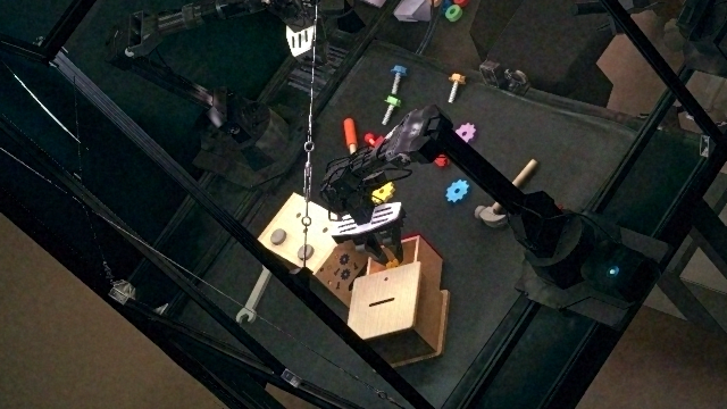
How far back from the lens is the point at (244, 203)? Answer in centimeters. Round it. 496 cm.
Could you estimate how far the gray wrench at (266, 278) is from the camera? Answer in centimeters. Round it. 480 cm.
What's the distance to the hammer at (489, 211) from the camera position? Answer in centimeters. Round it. 452 cm.
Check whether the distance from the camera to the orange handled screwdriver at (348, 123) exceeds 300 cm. Yes.
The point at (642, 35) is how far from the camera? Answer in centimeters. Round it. 409 cm.
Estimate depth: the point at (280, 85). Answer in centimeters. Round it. 516 cm.
